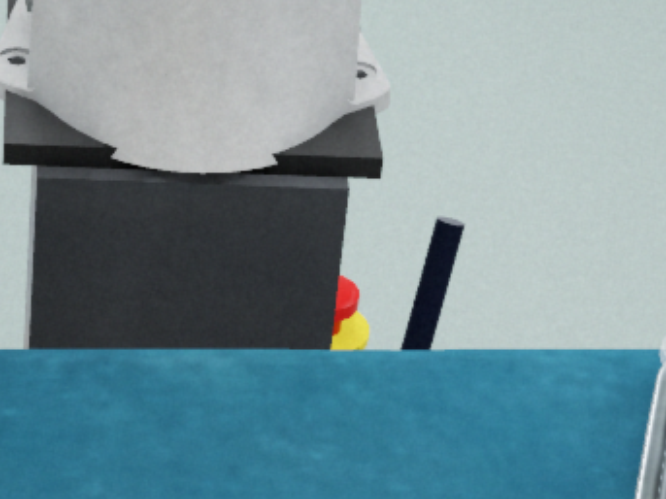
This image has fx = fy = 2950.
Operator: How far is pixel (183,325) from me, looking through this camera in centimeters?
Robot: 136 centimetres
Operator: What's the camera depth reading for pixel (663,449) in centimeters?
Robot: 115 centimetres
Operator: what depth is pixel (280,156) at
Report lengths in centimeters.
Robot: 132 centimetres
